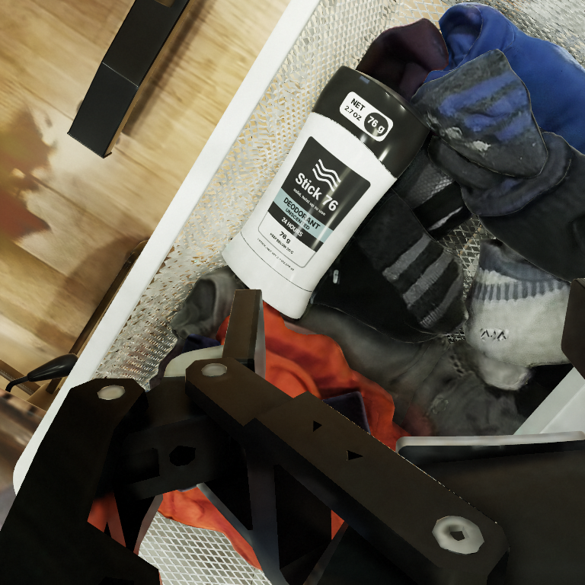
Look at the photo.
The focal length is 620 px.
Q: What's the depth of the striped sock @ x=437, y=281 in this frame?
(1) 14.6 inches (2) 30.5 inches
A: (1) 14.6 inches
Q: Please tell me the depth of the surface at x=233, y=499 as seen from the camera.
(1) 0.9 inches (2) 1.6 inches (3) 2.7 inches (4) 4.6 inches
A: (4) 4.6 inches
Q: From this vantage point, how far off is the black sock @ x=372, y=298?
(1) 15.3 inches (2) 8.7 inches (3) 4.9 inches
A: (1) 15.3 inches
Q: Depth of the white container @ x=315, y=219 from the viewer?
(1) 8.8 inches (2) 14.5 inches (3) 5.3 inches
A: (2) 14.5 inches
